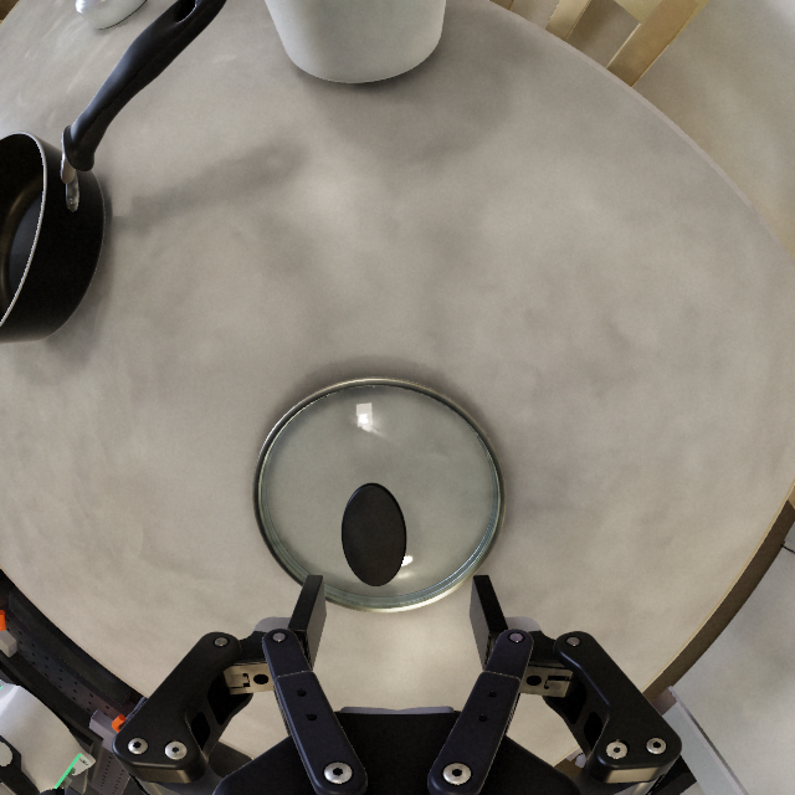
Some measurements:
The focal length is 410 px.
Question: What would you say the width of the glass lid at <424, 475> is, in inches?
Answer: The width across the glass lid at <424, 475> works out to 6.5in.

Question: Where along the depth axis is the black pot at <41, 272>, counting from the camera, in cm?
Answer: The distance between the lens and the black pot at <41, 272> is 18.3cm.

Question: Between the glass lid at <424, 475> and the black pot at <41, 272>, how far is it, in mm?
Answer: Measured point to point, the black pot at <41, 272> and the glass lid at <424, 475> are 282mm apart.

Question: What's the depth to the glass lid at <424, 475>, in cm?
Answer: The depth of the glass lid at <424, 475> is 23.6cm.

